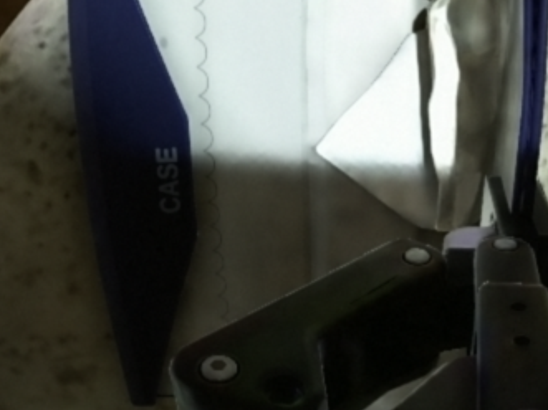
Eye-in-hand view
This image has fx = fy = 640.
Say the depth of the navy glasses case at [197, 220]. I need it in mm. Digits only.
192

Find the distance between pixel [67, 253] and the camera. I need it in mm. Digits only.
208

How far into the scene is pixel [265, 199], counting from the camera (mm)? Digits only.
190

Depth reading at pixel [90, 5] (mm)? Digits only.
160

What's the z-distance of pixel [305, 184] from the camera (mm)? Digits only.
188

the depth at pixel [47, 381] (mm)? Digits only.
229

